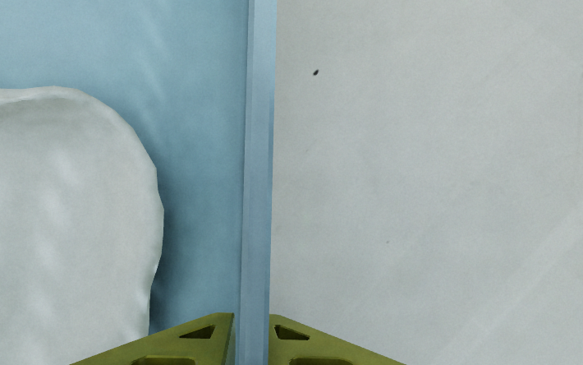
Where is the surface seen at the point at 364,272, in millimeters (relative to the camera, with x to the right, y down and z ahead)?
(30, 38, 187)

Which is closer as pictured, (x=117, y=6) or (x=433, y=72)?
(x=117, y=6)

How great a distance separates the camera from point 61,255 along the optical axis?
12.0 cm

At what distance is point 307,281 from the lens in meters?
0.186

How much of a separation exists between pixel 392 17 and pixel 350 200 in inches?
3.08

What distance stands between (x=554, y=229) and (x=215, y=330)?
162 millimetres

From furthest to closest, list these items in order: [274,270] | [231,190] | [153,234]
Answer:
[274,270]
[231,190]
[153,234]

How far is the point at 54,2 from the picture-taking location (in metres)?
0.148

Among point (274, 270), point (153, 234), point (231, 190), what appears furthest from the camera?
point (274, 270)

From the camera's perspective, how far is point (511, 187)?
0.190 meters

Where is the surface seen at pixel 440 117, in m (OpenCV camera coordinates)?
(0.061, -0.026, 0.192)

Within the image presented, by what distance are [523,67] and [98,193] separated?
0.565ft

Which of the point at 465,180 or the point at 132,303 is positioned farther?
the point at 465,180

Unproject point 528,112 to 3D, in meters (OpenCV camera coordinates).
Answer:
(0.095, -0.028, 0.193)

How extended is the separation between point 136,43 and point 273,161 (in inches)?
2.82

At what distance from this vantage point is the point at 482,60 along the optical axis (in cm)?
19.5

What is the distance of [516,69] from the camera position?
0.195 metres

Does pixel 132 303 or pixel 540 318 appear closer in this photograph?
pixel 132 303

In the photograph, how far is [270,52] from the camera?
2.43 inches

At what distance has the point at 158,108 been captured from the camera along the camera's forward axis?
0.476 feet

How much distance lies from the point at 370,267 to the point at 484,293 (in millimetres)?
47

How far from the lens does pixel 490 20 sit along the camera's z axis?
196mm

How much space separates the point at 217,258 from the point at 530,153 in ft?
0.445
